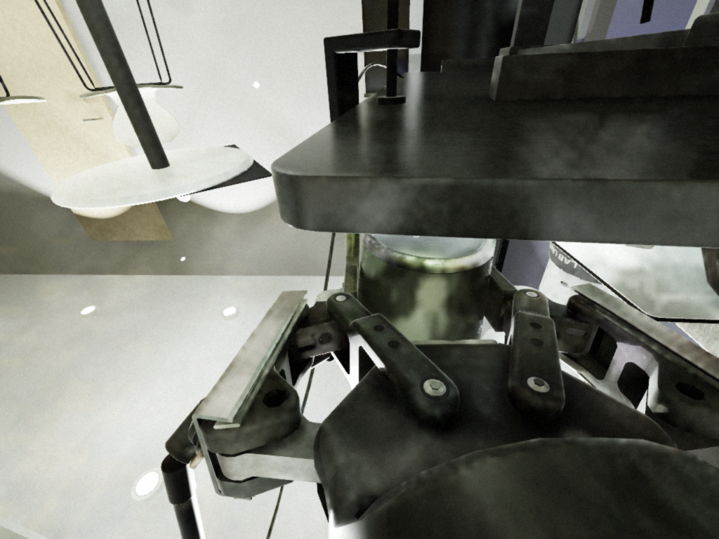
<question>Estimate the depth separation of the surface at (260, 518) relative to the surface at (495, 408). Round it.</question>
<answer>Roughly 145 centimetres</answer>
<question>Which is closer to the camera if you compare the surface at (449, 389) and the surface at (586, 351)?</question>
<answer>The surface at (449, 389)</answer>
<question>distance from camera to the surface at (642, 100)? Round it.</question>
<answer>Roughly 19 centimetres</answer>
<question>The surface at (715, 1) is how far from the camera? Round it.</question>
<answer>Roughly 109 centimetres</answer>
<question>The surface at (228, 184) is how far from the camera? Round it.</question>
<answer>Roughly 109 centimetres</answer>
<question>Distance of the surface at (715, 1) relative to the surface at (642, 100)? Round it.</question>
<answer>Roughly 166 centimetres</answer>
